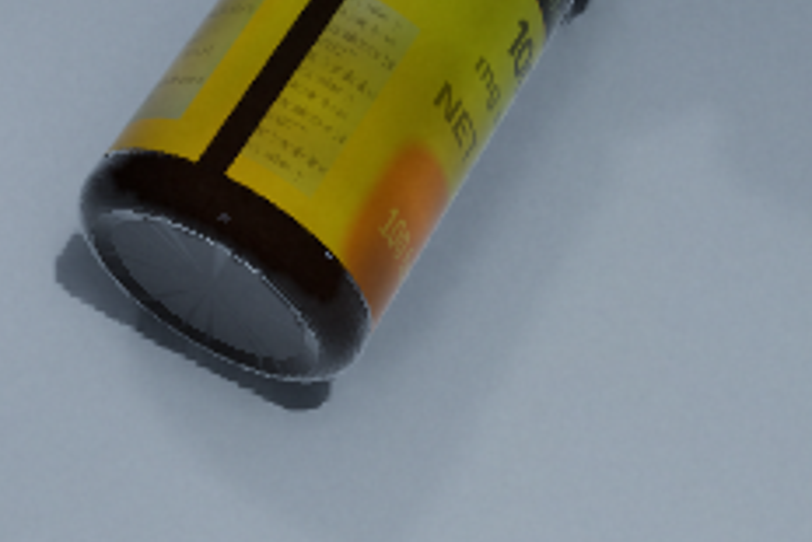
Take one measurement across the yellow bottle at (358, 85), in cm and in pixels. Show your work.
Real size: about 4.8 cm
Edges: (217, 0), (479, 159)
Apparent size = sqrt((479 - 217)^2 + (159 - 0)^2) = 306 px
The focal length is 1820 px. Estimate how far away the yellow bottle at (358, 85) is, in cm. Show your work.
Depth = focal length * real size / apparent size = 1820 * 4.8 / 306 = 28.5 cm
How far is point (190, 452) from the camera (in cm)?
29.4
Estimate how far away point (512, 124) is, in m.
0.33
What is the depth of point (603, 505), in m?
0.30
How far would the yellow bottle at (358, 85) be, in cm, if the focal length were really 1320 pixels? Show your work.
Depth = focal length * real size / apparent size = 1320 * 4.8 / 306 = 20.7 cm
